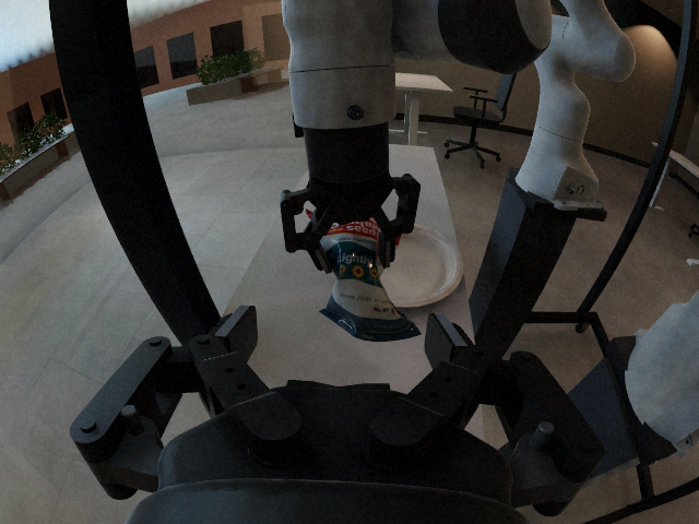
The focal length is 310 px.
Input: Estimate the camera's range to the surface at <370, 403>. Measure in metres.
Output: 0.077 m
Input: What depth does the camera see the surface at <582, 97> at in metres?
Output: 0.405 m
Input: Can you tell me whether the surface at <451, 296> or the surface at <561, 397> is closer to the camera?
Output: the surface at <561, 397>
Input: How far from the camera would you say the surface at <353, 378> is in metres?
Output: 0.373 m
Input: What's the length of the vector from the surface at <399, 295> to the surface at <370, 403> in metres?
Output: 0.409 m
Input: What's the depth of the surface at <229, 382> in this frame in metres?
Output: 0.073 m
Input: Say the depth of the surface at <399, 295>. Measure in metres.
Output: 0.480 m
